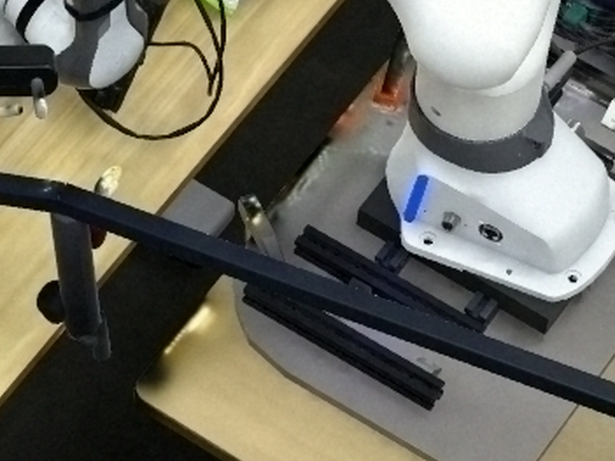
Find the distance between the spot at pixel 573,444 and the camera. Use feet. Number only.
11.6
Work out how far the spot at pixel 573,444 is from the spot at pixel 321,382. Use feet. Number only.
0.8
How far does the camera sit from the spot at pixel 165,170 (feet)? Number only.
12.7
Give me the depth of the spot at pixel 489,186. Use feet. Number only.
11.5
distance the spot at pixel 412,339 and the spot at pixel 42,281
Use feet. Number only.
2.2
Less than 20 feet from the camera: is that where the spot at pixel 412,339 is? Reply YES or NO.
YES
What's the camera's distance to the spot at pixel 500,207 (feet)? Number only.
11.5
How far from the camera would you say the spot at pixel 42,281 is (feet)? Number only.
12.4
